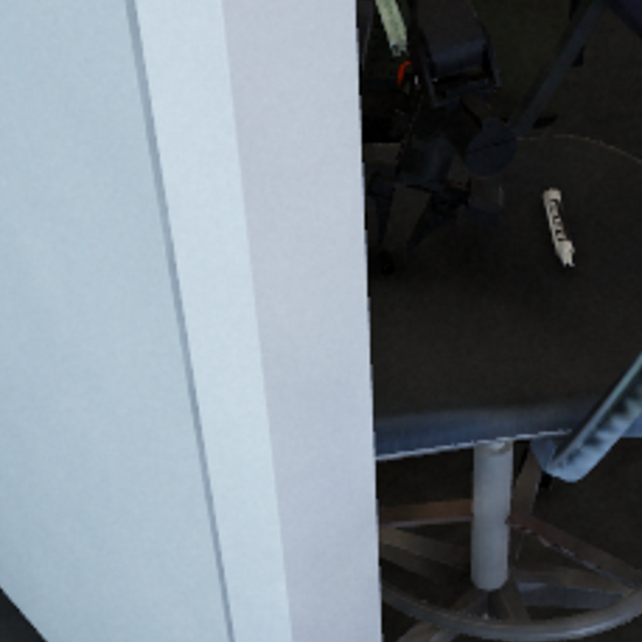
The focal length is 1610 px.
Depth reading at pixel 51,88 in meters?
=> roughly 1.29 metres
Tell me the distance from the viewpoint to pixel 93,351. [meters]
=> roughly 1.54 metres
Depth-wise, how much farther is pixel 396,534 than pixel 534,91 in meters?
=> roughly 0.37 metres
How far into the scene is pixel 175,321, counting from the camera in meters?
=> roughly 1.33 metres
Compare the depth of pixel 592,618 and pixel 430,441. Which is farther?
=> pixel 592,618
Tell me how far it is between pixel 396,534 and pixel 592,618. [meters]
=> roughly 0.44 metres
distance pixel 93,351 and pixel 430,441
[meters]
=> roughly 0.36 metres
